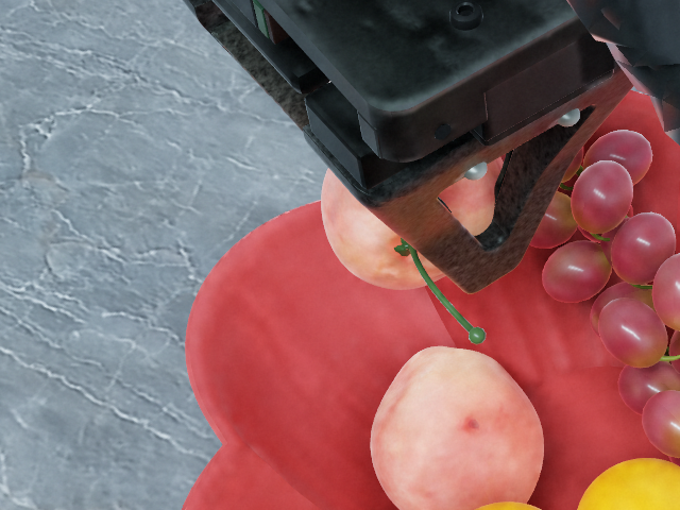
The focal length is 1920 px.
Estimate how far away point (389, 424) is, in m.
0.443
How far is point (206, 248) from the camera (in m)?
0.528
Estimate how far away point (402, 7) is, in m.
0.327
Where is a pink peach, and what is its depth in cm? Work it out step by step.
Pixel: (438, 420)
Edge pixels: (371, 428), (541, 428)
Apparent span = 541 - 371 = 170 px
True span ~ 3.9 cm
Depth = focal length * true span / apparent span = 1920 * 3.9 / 170 = 44.0 cm
